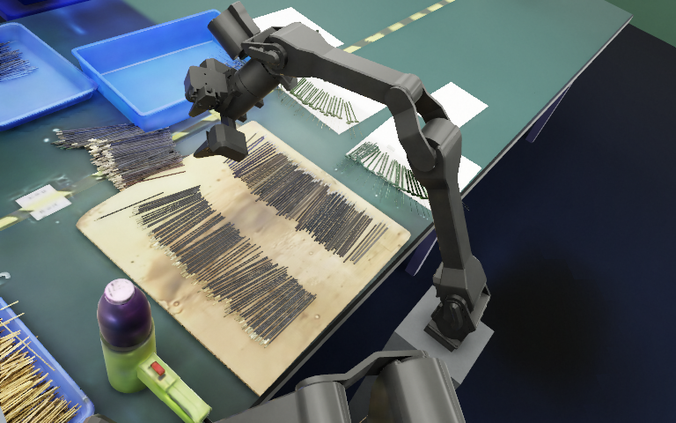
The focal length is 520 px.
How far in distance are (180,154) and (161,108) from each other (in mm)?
99

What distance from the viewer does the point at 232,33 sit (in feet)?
2.474

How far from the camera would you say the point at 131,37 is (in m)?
1.193

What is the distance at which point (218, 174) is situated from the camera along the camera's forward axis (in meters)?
1.040

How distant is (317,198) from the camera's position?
105.7 centimetres

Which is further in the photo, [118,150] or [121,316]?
[118,150]

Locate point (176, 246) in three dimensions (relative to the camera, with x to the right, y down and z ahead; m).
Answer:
(-0.283, 0.061, 0.903)

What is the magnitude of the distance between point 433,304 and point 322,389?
2.033 ft

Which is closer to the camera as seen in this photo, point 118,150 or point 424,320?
point 424,320

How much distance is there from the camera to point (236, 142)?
0.797 meters

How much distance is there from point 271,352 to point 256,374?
0.139 ft

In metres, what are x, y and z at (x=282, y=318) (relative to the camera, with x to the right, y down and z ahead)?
(-0.092, 0.178, 0.859)

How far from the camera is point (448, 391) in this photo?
39.9 centimetres

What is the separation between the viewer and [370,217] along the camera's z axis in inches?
41.50

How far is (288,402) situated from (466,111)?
46.74 inches

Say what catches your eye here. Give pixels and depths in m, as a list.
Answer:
- blue tray [56,94]: 1.097 m
- light tan wooden board [182,301]: 0.839 m
- dark rods [316,220]: 1.019 m
- white sheet [363,109]: 1.317 m

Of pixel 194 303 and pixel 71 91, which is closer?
pixel 194 303

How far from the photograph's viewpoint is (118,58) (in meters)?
1.189
